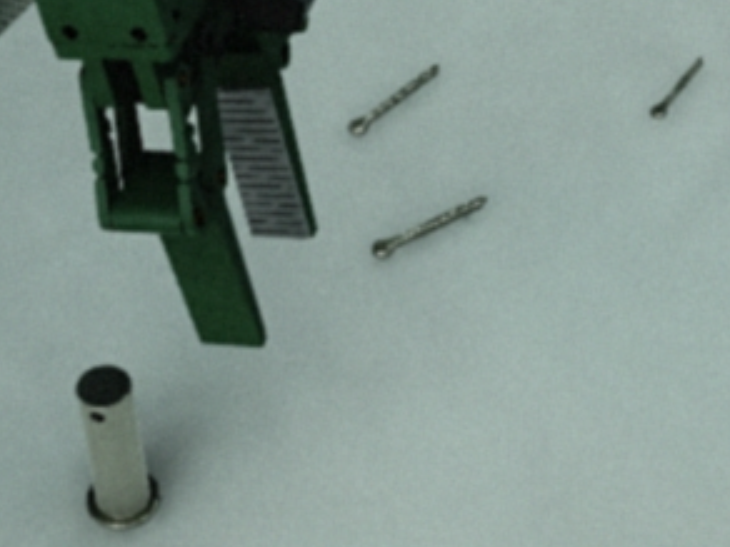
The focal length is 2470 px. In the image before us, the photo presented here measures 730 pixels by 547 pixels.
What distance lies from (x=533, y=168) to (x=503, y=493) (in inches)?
6.55

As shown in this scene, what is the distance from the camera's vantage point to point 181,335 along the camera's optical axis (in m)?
0.95

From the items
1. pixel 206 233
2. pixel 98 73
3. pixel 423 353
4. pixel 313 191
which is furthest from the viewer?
pixel 313 191

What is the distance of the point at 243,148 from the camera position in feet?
2.79

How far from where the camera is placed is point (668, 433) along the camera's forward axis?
90.9cm

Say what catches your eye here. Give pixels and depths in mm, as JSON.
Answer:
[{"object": "silver metal pin", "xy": [111, 408], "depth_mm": 843}]

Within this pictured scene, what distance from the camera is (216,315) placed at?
2.723ft

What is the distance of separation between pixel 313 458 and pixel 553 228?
0.15 metres

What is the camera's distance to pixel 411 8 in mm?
1075

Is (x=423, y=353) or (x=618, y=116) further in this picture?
(x=618, y=116)

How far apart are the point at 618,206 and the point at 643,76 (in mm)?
78

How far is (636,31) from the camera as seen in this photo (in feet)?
3.48

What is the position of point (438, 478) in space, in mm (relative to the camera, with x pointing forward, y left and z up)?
(899, -27, -74)

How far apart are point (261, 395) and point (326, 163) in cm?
12.5

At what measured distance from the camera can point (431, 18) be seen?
1.07m

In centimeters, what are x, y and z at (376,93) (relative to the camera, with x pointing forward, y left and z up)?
(103.9, -0.5, 7.6)

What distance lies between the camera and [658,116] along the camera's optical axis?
101.9 centimetres

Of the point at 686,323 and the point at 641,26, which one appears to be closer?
the point at 686,323
